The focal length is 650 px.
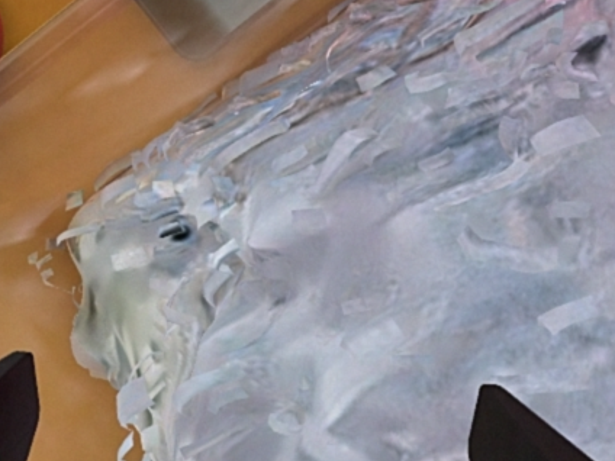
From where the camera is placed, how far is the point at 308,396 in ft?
0.56

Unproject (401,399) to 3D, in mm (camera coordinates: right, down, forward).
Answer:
(20, 37, 157)

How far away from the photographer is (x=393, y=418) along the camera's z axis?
158 millimetres

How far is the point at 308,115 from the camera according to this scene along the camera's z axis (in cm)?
20.6

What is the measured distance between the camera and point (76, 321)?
10.24 inches

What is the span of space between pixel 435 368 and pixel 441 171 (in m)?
0.06

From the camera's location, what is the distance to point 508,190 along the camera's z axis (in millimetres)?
180

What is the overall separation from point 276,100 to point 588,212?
0.11 meters

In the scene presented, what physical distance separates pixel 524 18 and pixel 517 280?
3.47 inches

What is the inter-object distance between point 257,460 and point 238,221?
67 millimetres

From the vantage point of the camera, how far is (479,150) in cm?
19.1

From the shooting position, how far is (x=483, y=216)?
17.7 centimetres

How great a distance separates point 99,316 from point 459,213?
150 mm

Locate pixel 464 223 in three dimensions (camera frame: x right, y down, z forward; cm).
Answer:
(4.0, -0.3, 17.4)

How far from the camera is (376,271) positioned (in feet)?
0.57

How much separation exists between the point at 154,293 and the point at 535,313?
0.12 meters

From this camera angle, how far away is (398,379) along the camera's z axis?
157 millimetres

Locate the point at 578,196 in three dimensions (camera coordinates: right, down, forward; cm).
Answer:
(6.9, -1.0, 17.7)
